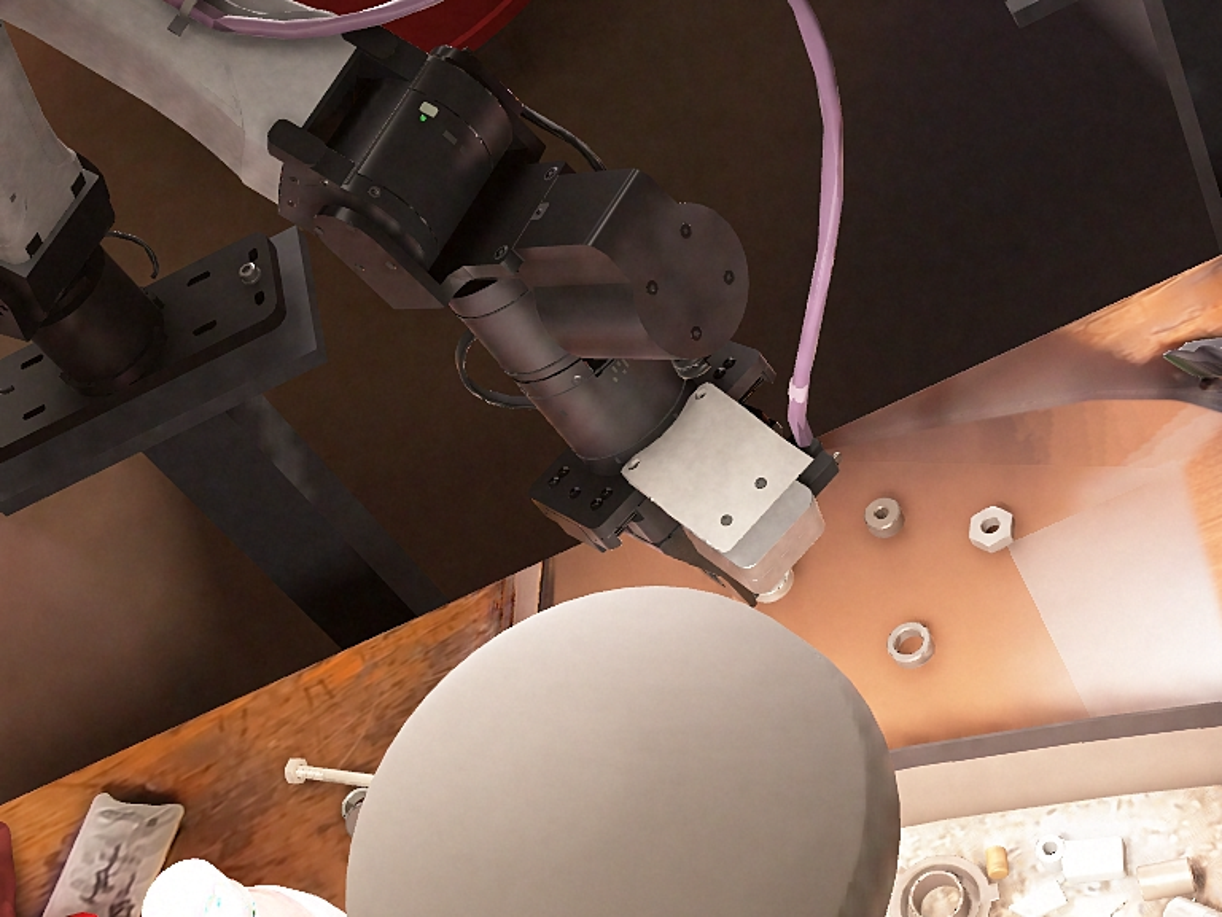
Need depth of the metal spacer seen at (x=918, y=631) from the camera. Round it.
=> The metal spacer seen at (x=918, y=631) sits about 93 cm away.
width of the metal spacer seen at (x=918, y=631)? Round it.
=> Maybe 2 cm.
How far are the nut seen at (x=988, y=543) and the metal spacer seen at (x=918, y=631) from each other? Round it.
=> It comes to 5 cm.
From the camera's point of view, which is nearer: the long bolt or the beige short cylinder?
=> The beige short cylinder.
